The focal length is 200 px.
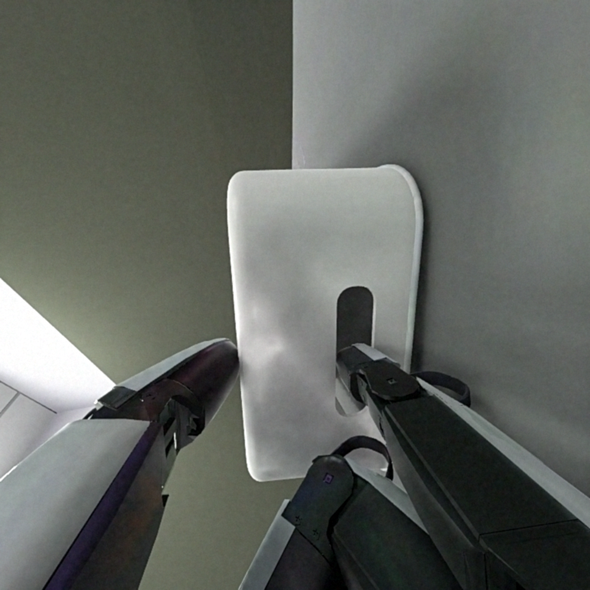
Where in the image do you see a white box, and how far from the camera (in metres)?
[376,228], 0.092 metres

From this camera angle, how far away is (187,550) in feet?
3.591

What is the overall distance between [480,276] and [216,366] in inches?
4.29

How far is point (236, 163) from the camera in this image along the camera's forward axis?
32.64 inches

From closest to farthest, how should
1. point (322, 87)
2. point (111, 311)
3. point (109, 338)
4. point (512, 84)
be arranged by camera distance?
point (512, 84)
point (322, 87)
point (111, 311)
point (109, 338)

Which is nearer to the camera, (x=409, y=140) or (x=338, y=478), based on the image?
(x=338, y=478)

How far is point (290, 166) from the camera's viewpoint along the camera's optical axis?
874mm

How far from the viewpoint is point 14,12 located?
53.2 cm

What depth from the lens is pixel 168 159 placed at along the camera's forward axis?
77.8 centimetres

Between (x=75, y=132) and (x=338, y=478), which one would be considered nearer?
(x=338, y=478)

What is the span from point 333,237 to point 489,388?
0.276ft

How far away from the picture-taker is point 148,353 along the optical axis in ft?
4.569

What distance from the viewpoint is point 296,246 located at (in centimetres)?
8.9

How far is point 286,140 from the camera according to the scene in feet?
2.673

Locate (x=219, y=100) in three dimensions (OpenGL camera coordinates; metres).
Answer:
(-0.266, 0.683, -0.707)

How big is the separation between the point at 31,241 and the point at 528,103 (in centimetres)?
143.5

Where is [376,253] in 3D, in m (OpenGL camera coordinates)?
(0.038, 0.019, -0.094)

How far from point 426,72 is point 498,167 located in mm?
58
